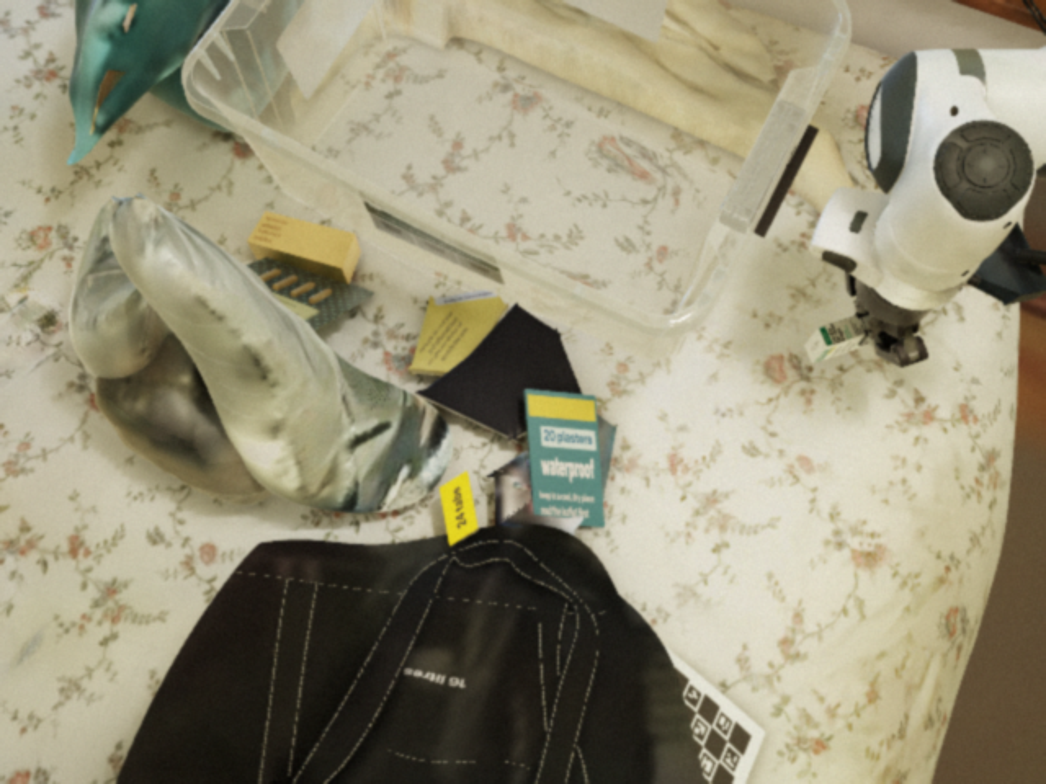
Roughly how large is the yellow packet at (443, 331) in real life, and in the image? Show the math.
Physical size ≈ 12.3 cm
Edges: (408, 371), (481, 290)
Size in the image = √((481 - 408)² + (371 - 290)²) = 109 px
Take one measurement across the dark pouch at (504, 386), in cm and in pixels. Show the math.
Physical size ≈ 13.5 cm
Edges: (468, 419), (560, 337)
Size in the image = √((560 - 468)² + (419 - 337)²) = 123 px
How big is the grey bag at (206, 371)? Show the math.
Physical size ≈ 37.7 cm
Edges: (76, 273), (391, 511)
Size in the image = √((391 - 76)² + (511 - 273)²) = 395 px
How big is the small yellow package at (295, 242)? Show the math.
Physical size ≈ 11.9 cm
Edges: (253, 231), (357, 260)
Size in the image = √((357 - 253)² + (260 - 231)²) = 108 px
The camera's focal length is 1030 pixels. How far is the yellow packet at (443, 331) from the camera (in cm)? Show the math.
Distance from the camera = focal length · physical size / size in the image = 1030 · 12.3 / 109 = 116.2 cm
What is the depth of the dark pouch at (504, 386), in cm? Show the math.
Distance from the camera = focal length · physical size / size in the image = 1030 · 13.5 / 123 = 113.0 cm
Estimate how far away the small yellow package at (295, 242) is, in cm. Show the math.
Distance from the camera = focal length · physical size / size in the image = 1030 · 11.9 / 108 = 113.5 cm
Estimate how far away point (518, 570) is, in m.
1.012
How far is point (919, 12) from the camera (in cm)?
121.7
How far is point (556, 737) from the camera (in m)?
0.878
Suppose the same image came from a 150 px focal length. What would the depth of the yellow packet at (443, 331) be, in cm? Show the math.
Distance from the camera = focal length · physical size / size in the image = 150 · 12.3 / 109 = 16.9 cm
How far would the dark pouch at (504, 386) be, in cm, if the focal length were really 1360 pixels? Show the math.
Distance from the camera = focal length · physical size / size in the image = 1360 · 13.5 / 123 = 149.3 cm
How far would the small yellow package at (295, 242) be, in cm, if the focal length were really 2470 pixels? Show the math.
Distance from the camera = focal length · physical size / size in the image = 2470 · 11.9 / 108 = 272.2 cm
